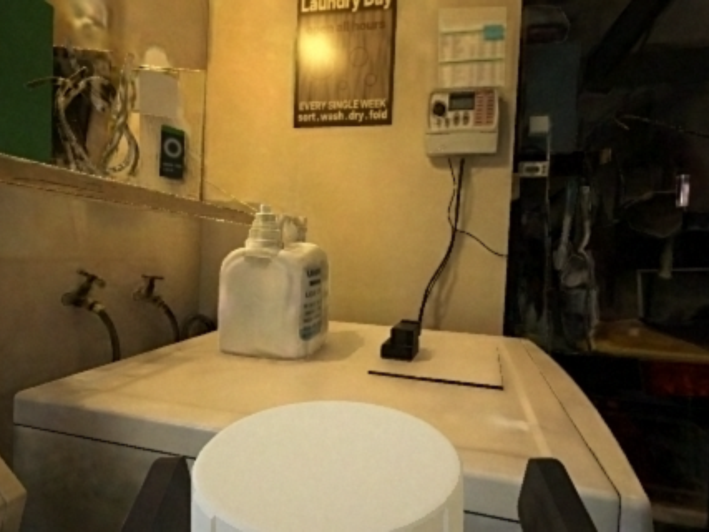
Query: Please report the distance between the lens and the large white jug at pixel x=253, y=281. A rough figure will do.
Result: 72 centimeters.
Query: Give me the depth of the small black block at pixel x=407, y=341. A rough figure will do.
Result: 75 centimeters.
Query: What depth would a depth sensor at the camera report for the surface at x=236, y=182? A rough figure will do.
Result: 129 centimeters.
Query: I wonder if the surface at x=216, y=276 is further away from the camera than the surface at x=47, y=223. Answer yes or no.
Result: Yes.
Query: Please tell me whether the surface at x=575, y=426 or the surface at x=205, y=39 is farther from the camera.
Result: The surface at x=205, y=39.
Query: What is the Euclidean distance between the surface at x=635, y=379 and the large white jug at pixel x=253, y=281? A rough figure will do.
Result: 121 centimeters.
